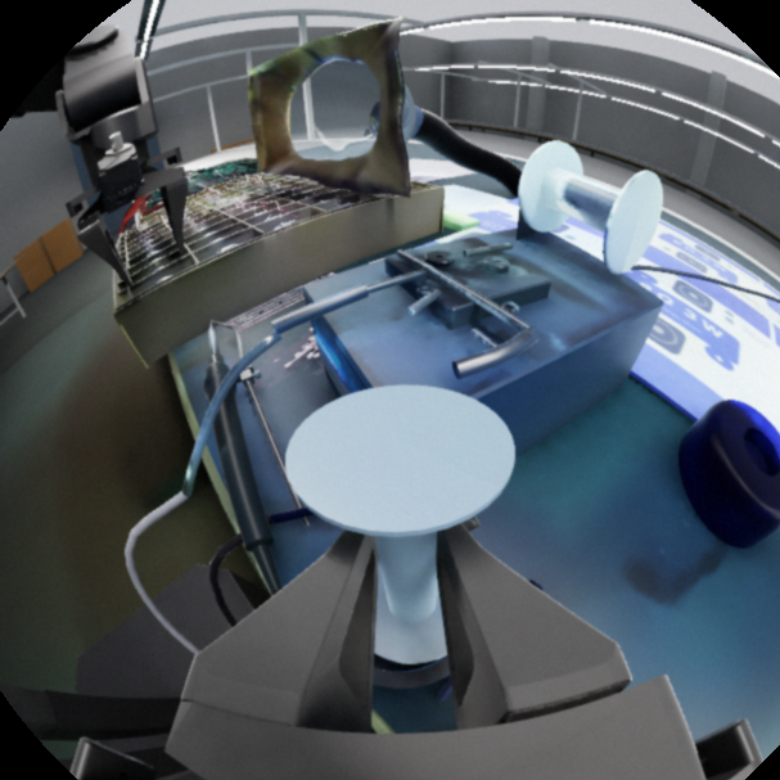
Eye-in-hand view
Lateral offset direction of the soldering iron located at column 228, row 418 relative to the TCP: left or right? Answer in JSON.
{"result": "left"}

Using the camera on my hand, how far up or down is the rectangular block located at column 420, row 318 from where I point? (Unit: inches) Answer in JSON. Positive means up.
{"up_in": 1.9}

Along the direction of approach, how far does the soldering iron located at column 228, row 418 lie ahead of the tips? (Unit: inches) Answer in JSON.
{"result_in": 3.5}

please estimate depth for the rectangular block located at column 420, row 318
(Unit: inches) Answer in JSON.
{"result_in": 6.0}

